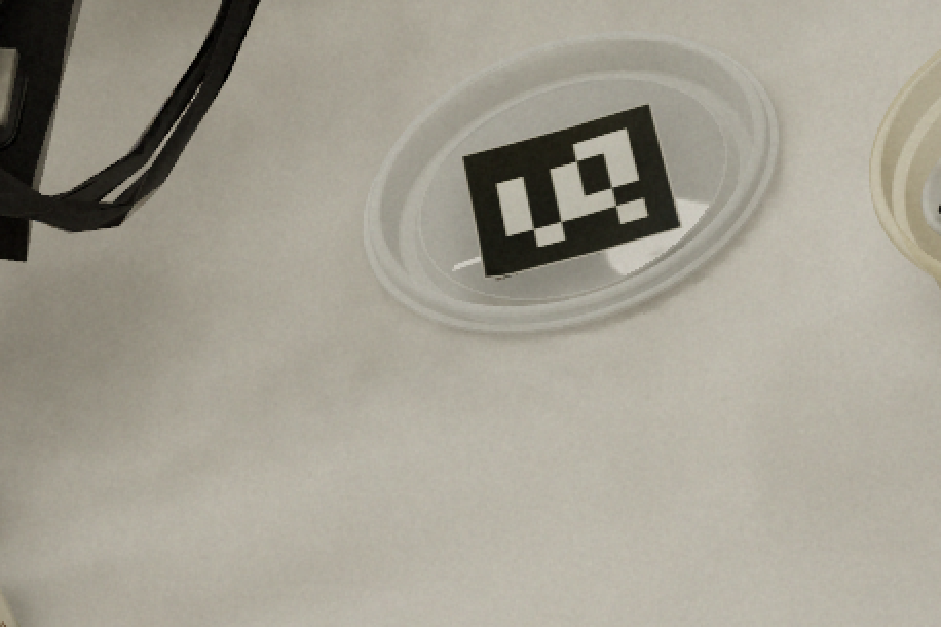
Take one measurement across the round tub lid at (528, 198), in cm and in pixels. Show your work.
Real size ~ 12.1 cm
Edge pixels: (368, 263), (772, 101)
Size in pixels = sqrt((772 - 368)**2 + (263 - 101)**2) = 435 px
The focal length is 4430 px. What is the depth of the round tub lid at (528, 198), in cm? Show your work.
Depth = focal length * real size / size in pixels = 4430 * 12.1 / 435 = 123.2 cm
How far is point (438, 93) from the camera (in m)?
1.29
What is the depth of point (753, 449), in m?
1.15
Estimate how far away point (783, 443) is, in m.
1.15
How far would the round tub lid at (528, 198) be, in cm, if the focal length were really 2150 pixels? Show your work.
Depth = focal length * real size / size in pixels = 2150 * 12.1 / 435 = 59.8 cm
